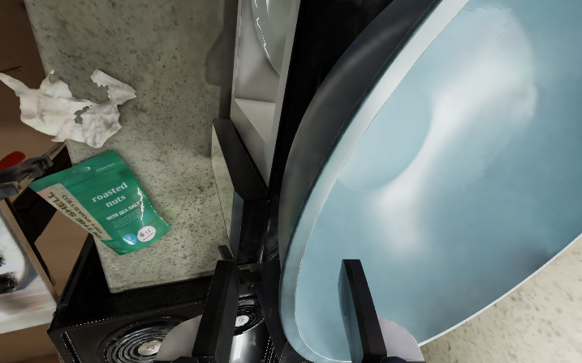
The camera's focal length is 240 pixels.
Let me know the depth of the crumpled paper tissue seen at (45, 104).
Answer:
Relative to the camera, the crumpled paper tissue seen at (45, 104) sits at a depth of 0.343 meters.
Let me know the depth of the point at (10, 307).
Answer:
Relative to the camera, the point at (10, 307) sits at a depth of 0.535 meters.
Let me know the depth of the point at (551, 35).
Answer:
Relative to the camera, the point at (551, 35) sits at a depth of 0.171 meters.
